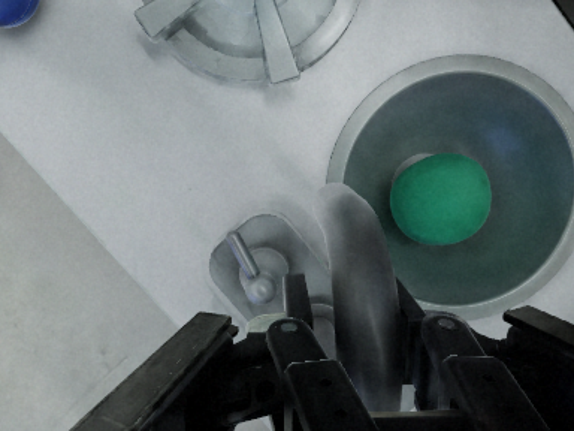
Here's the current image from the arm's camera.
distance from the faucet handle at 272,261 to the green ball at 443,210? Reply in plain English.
Approximately 11.9 cm.

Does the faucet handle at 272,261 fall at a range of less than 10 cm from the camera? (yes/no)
No

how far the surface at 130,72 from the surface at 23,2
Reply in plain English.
It comes to 6.4 cm.

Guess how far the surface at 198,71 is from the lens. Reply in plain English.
It's roughly 27.6 cm from the lens.

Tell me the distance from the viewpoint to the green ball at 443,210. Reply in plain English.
About 29.7 cm.

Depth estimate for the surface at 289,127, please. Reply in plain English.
I'd say 28.3 cm.

